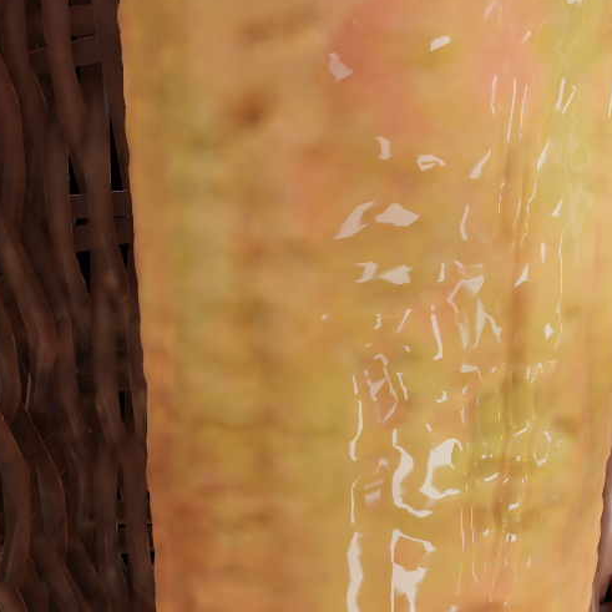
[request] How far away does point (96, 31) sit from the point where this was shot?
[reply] 0.11 m
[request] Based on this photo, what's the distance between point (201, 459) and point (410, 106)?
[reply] 0.03 m
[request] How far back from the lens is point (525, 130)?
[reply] 0.06 m
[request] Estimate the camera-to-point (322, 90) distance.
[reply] 0.06 m
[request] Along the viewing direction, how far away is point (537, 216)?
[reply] 0.07 m
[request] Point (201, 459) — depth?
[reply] 0.07 m
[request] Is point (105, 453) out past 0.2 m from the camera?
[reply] no
